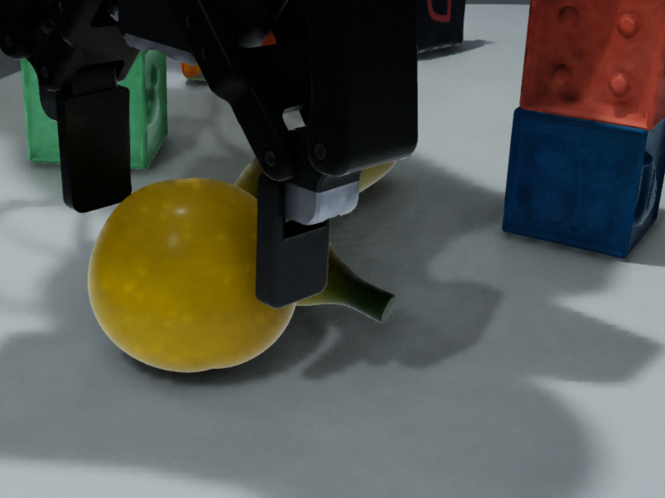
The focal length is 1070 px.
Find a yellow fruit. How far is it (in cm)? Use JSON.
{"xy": [163, 256], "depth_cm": 29.4}
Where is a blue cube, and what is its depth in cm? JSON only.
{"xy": [554, 170], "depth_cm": 43.0}
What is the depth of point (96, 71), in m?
0.33
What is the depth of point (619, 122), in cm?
41.0
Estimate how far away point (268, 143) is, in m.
0.27
